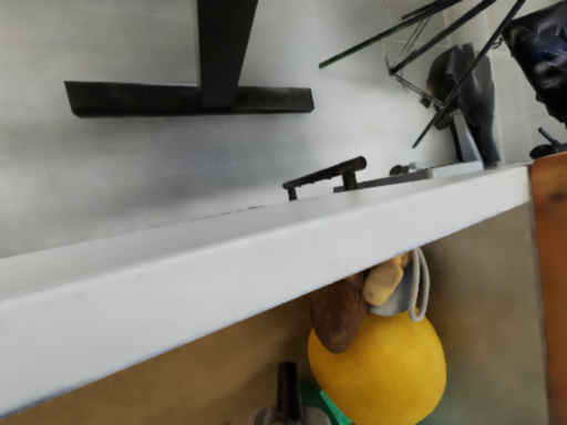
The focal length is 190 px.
farthest of the point at (173, 2) and the point at (424, 325):
The point at (173, 2).
the point at (527, 260) → the point at (70, 318) length:
12.1 cm.
the point at (527, 260) depth from viewpoint:
6.9 cm.
spatial distance the point at (424, 325) to the point at (471, 414):
5.7 cm.
